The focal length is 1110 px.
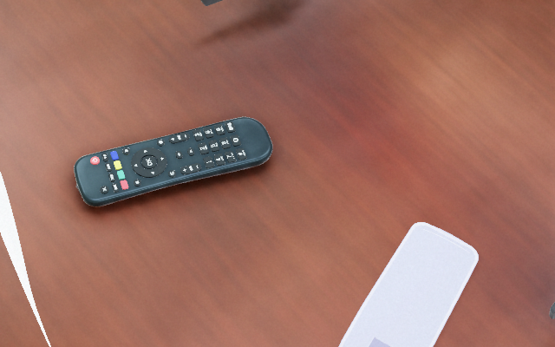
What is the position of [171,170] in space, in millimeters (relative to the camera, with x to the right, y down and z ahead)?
(-77, -2, 801)

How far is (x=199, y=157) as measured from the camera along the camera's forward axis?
31.92 inches

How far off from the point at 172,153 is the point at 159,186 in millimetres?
29

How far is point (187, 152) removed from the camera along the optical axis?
0.811 metres

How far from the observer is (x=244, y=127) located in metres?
0.829

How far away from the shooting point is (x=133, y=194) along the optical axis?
2.600 ft

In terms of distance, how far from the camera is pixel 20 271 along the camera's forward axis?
0.465 m

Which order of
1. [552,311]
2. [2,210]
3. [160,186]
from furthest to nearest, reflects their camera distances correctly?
[160,186], [552,311], [2,210]

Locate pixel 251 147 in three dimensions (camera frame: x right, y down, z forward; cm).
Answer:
(-2.0, -1.9, 81.9)

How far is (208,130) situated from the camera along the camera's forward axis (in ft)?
2.701

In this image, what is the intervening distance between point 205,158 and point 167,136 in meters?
0.035

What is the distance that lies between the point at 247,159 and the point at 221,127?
0.034 meters

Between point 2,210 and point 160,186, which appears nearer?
point 2,210

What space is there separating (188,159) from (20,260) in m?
0.327

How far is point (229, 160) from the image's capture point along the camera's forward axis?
81.0 cm

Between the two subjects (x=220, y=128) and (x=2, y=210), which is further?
(x=220, y=128)

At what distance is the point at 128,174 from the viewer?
798mm
